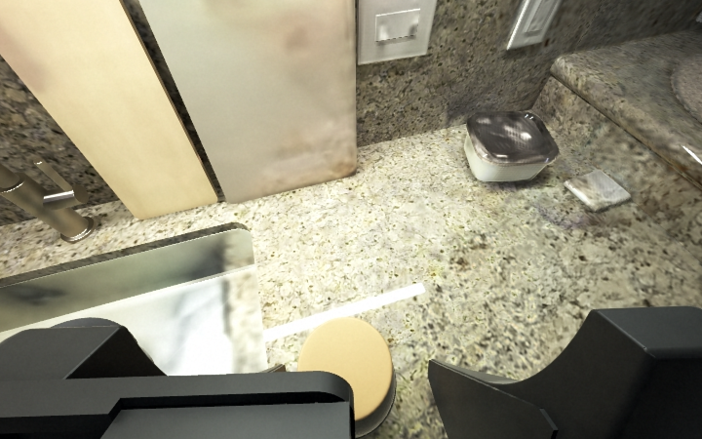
Input: Tell me which of the wooden board located at (120, 135) and the lidded dish located at (505, 156) is more distant from the lens.
Output: I think the lidded dish.
Input: Along the viewing direction, how far away is the point at (239, 329) in cm? No need to be exact.
Output: Approximately 53 cm.
Input: Is the point at (682, 390) in front of the small white rectangular packet located at (599, 190), as seen from the camera? Write 1 for yes and 0 for no.
Output: 1
Input: Distance of the point at (414, 46) from the lens in cm? No need to be exact.
Output: Estimated at 45 cm.
Input: If you stretched a string from the small white rectangular packet located at (599, 190) straight to the lidded dish located at (505, 156), how long would it be in cm? No need to be exact.
Output: That's roughly 19 cm.
